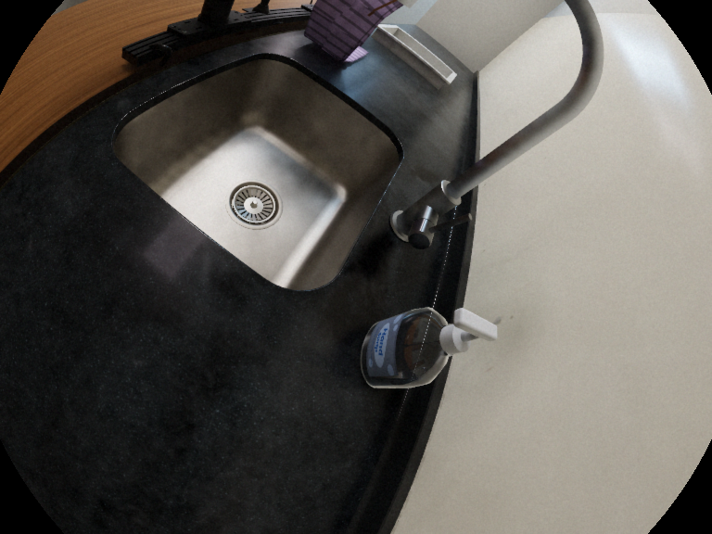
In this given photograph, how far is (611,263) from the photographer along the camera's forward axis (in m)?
0.19

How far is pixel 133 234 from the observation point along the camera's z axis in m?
0.22

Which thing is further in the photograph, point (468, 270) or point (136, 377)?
point (468, 270)

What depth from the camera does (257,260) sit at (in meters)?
0.50

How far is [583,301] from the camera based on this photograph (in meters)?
0.21

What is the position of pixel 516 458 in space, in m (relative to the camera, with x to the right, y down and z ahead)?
(0.141, 0.168, 0.168)

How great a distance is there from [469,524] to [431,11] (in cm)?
252.6

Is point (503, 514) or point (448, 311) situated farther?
point (448, 311)

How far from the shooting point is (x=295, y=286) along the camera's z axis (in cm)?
50.4

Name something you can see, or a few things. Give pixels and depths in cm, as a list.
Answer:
- tub [419,53]: 94.6 cm
- tap lever [417,235]: 33.4 cm
- sink strainer [251,207]: 54.0 cm
- soap bottle [417,339]: 24.1 cm

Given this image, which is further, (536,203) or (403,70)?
(403,70)

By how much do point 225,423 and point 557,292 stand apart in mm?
368

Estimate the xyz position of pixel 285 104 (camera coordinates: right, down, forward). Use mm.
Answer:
(-173, -397, 568)

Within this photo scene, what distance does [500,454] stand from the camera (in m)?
0.18

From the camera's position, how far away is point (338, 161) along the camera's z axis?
0.65 m

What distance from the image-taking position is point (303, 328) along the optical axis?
0.946 feet

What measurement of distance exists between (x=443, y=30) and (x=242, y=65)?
1.97 meters

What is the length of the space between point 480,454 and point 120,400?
1.129 ft
